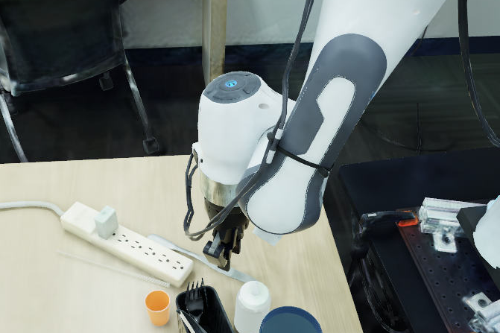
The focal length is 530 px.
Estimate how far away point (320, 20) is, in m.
0.497
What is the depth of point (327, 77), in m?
0.483
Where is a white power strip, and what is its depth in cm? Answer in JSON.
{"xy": [128, 251], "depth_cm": 92.0}
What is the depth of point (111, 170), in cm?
109.1
